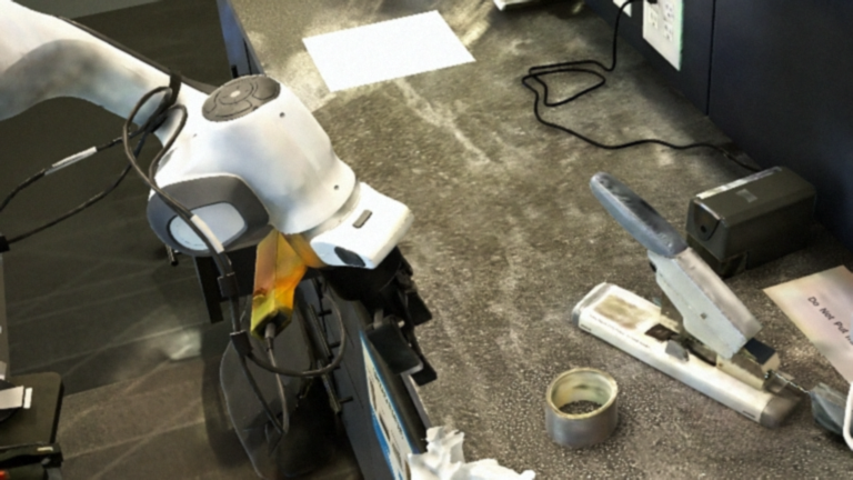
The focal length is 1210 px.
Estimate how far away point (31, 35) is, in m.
1.01
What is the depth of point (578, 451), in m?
1.38
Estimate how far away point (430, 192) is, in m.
1.82
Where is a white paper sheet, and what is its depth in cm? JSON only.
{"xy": [403, 43], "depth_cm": 221.6}
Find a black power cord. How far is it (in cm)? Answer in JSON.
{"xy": [558, 103], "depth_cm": 199.2}
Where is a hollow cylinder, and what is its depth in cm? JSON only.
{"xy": [579, 386], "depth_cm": 142.6}
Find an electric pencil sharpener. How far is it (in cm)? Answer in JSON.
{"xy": [784, 203], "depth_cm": 157.2}
